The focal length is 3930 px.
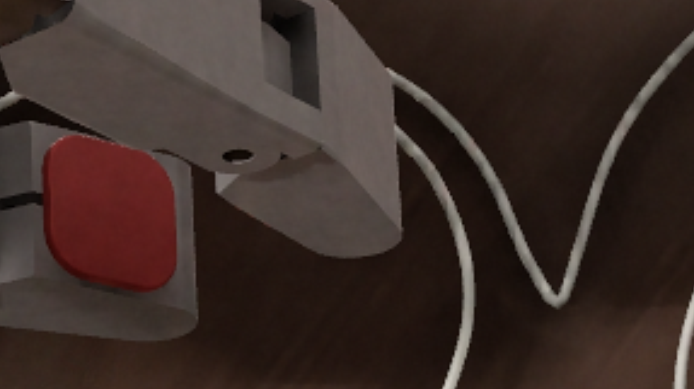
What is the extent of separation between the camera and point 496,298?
2.835 ft

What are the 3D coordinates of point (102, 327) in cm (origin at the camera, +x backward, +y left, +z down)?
(-80.4, 5.0, 2.7)

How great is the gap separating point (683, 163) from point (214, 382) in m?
0.12

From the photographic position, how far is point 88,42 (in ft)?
2.24

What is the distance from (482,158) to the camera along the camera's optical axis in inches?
34.65

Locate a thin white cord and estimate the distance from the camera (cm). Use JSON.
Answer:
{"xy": [436, 109], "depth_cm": 89.1}

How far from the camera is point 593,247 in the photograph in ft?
2.82

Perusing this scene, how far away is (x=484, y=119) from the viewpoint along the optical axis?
890 mm

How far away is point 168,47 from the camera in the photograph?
27.32 inches

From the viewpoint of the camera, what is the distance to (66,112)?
707 mm

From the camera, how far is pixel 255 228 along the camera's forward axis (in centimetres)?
90.1

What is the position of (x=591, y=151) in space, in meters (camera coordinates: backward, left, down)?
(-0.873, -0.054, -0.010)
